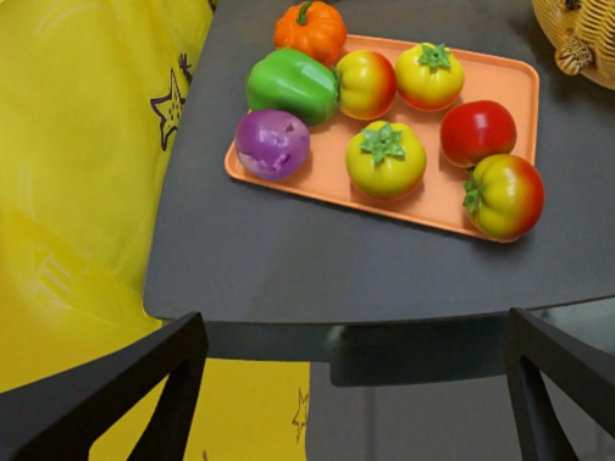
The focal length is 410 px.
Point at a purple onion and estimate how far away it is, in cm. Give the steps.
Pixel: (277, 155)
Opposite edges: (236, 126), (303, 159)
Size in pixels = sqrt((303 - 236)^2 + (159 - 126)^2) = 75 px
Real size ≈ 7.3 cm
Distance = focal length * real size / size in pixels = 410 * 7.3 / 75 = 39.9 cm
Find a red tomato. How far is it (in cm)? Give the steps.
Pixel: (465, 148)
Opposite edges: (441, 149), (512, 116)
Size in pixels = sqrt((512 - 441)^2 + (149 - 116)^2) = 78 px
Real size ≈ 7.0 cm
Distance = focal length * real size / size in pixels = 410 * 7.0 / 78 = 36.8 cm
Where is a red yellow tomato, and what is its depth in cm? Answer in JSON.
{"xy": [500, 184], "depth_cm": 29.7}
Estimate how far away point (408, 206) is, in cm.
37.5
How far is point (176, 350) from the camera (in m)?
0.091
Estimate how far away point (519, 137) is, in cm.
39.1
